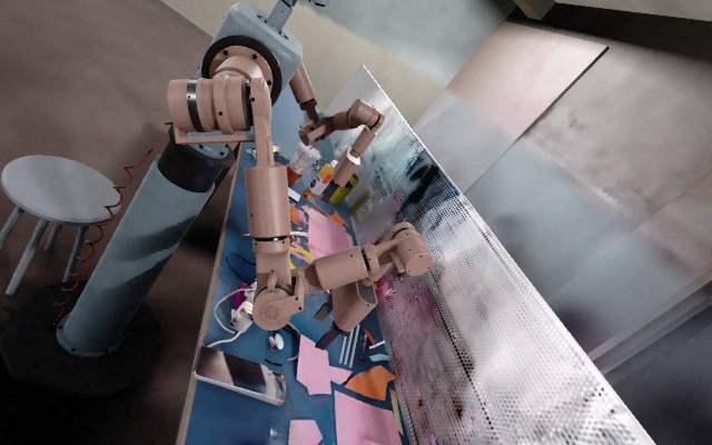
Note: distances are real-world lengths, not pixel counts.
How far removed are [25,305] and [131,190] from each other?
914mm

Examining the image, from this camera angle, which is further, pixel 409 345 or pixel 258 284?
pixel 409 345

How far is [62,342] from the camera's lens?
1.298 metres

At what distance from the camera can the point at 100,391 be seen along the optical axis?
127.3 centimetres

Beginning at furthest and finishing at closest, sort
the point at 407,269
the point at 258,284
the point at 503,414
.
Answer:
the point at 503,414
the point at 407,269
the point at 258,284

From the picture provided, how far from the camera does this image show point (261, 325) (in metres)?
0.634

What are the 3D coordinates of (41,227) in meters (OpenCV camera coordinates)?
(-1.038, 0.017, 1.262)

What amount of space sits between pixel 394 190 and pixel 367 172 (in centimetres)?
33.2

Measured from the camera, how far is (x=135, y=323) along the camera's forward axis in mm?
1526

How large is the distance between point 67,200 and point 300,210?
0.796m

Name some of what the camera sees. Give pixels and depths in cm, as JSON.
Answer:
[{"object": "large pink paper sheet", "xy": [324, 235], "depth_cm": 156.2}, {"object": "white power adapter", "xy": [244, 318], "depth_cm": 89.4}, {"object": "power bank", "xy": [278, 394], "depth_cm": 83.6}, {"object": "stool", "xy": [32, 180], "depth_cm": 123.0}, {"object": "phone", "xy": [224, 364], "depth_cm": 79.2}]

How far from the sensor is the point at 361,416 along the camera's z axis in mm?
965

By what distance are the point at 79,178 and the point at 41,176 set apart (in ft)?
0.367

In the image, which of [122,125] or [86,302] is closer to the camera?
[86,302]

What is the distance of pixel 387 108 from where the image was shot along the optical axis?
2.150 meters

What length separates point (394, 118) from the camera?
2.014 m

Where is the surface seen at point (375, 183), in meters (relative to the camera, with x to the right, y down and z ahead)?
(0.094, -0.191, 1.852)

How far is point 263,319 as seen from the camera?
2.077ft
